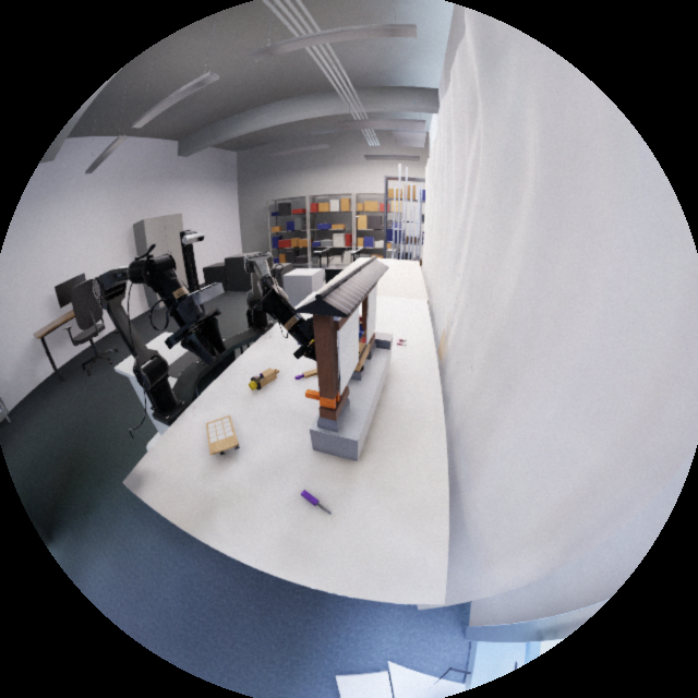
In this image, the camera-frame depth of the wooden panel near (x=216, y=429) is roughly 0.563 m.
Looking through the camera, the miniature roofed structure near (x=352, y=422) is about 0.523 m away.
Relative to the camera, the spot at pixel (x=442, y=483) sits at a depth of 0.452 m.
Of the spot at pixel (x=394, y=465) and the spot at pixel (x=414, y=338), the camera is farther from the spot at pixel (x=414, y=338).
